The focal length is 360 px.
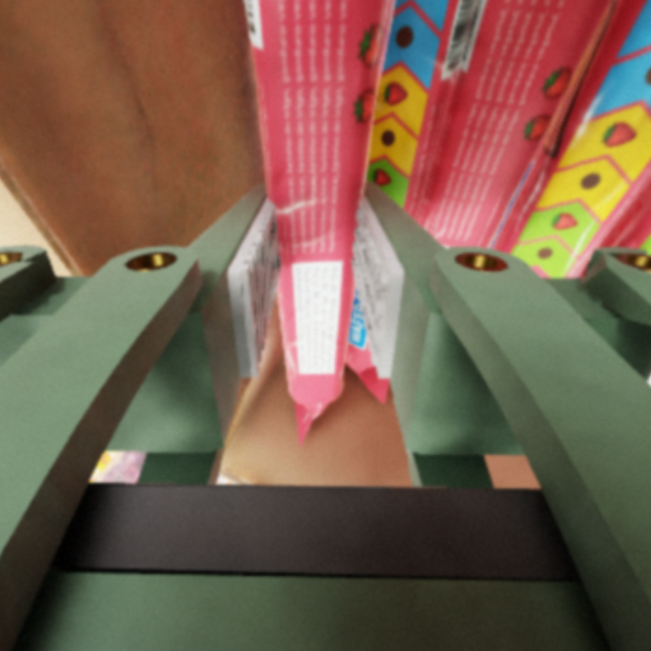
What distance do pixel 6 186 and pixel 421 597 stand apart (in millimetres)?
85

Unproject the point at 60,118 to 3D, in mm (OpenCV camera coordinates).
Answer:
(-50, -39, 62)

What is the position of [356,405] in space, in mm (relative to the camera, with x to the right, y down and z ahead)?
(17, 44, 215)

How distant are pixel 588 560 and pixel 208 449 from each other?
4.6 cm

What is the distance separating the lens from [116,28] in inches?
2.57

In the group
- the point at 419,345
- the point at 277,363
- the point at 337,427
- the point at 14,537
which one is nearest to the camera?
the point at 14,537

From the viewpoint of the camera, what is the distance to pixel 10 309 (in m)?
0.04

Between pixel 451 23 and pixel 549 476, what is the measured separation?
4.06 inches

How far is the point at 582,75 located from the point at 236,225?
91 millimetres

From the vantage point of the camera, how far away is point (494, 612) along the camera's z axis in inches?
0.75

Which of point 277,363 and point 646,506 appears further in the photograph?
point 277,363

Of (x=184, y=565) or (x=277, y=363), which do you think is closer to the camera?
(x=184, y=565)

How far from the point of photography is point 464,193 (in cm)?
11.1

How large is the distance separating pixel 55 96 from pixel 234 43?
5.9 cm

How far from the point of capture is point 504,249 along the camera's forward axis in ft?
0.41

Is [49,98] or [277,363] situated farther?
[277,363]

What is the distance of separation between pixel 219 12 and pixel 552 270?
0.410 ft

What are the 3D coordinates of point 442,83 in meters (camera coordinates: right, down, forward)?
(0.031, -0.066, 0.093)

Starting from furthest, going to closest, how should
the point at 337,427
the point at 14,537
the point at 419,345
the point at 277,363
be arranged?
the point at 277,363 > the point at 337,427 > the point at 419,345 > the point at 14,537

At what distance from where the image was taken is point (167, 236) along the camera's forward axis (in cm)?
10.0

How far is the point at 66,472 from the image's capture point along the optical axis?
21 mm

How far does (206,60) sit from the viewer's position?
0.293 feet

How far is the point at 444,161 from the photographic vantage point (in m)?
0.11
